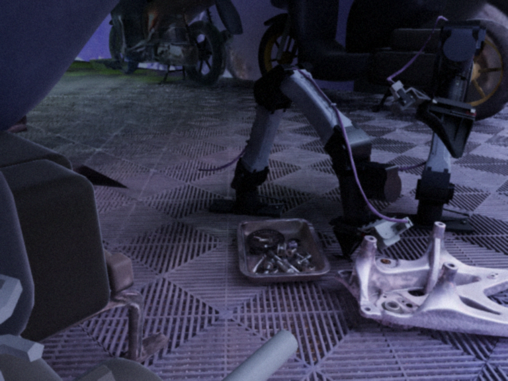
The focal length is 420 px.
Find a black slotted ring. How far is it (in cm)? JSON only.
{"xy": [251, 240], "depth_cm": 103.4}
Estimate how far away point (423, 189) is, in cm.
106.3
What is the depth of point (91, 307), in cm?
48.8
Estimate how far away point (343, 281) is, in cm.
81.0
